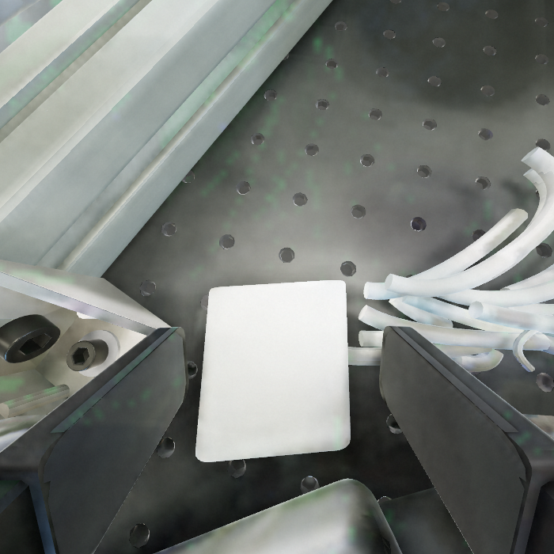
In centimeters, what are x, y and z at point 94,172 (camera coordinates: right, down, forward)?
(-5.2, -3.1, 6.5)

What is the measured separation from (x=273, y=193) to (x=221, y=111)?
1.56 inches

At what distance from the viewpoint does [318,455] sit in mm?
79

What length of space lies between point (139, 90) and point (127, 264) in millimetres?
61

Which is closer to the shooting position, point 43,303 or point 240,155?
point 43,303

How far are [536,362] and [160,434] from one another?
0.125 metres

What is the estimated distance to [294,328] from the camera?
6.4cm

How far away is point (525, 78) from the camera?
9.8 centimetres

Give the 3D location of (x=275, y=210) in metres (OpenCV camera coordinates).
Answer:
(0.000, -0.029, 0.094)

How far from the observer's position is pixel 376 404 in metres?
0.080

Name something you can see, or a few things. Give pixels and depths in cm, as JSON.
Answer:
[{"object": "white charger", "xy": [299, 371], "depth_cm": 6.2}]

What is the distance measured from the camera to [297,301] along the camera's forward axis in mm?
65

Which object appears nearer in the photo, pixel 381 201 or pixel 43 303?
pixel 43 303

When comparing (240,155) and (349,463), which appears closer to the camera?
(349,463)

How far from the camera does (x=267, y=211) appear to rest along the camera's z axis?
0.094 m

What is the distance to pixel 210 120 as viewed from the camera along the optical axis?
8.9 centimetres

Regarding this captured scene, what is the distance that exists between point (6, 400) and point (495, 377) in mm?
157

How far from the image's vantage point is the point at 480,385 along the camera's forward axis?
0.123ft
